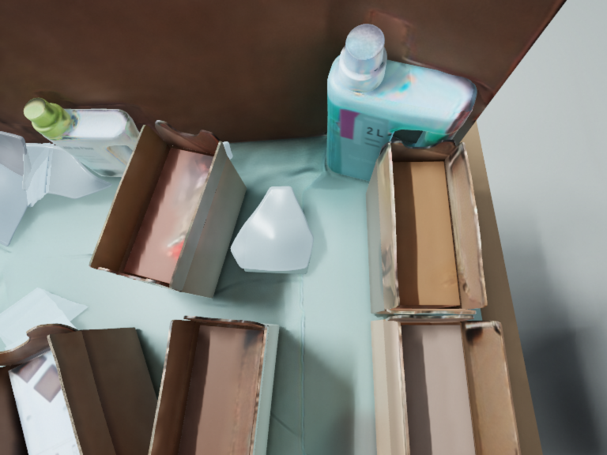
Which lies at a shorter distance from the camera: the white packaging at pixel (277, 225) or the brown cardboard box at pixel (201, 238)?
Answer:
The brown cardboard box.
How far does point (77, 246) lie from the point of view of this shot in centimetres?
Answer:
65.0 cm.
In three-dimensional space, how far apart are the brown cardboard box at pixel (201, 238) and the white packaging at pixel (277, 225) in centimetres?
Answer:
13.2 cm.
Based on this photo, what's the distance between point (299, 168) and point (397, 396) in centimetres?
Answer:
42.4 cm.
